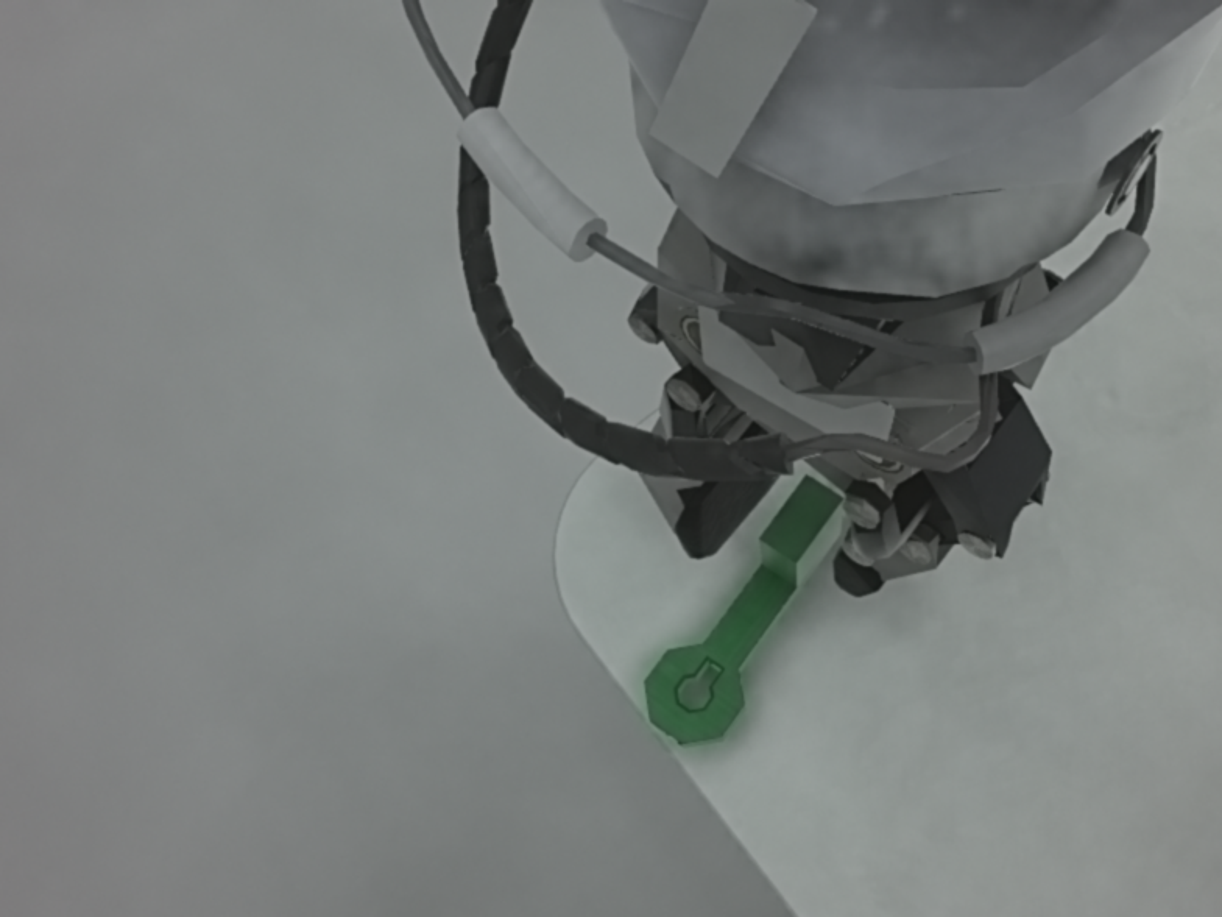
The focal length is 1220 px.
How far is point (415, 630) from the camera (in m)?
1.043
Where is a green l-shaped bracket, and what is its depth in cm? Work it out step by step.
Location: (797, 532)
Opposite edges: (666, 734), (841, 496)
Apparent size = √((841 - 666)² + (734 - 496)²) = 295 px
Actual size ≈ 7.9 cm
Distance = focal length × actual size / apparent size = 1220 × 7.9 / 295 = 32.7 cm
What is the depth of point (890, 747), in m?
0.327
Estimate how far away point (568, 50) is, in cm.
122.7
